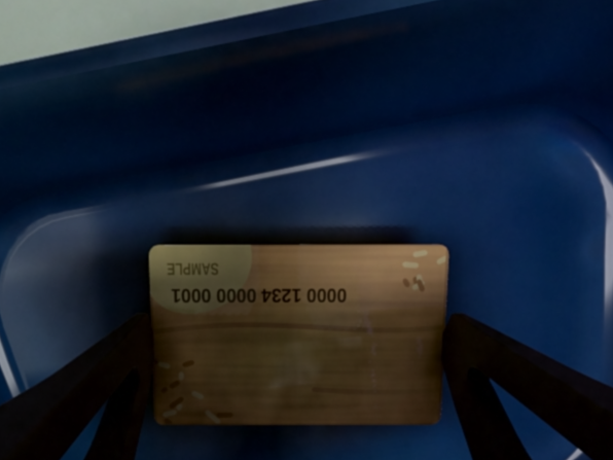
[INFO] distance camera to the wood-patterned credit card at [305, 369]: 9.6 centimeters
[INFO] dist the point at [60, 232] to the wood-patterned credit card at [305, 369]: 9.5 centimeters
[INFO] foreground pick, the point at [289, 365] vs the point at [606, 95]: the point at [289, 365]
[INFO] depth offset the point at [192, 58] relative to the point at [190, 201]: -5.6 centimeters
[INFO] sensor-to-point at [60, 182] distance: 9.8 centimeters
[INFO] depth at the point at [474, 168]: 12.6 centimeters
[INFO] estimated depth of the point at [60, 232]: 10.6 centimeters
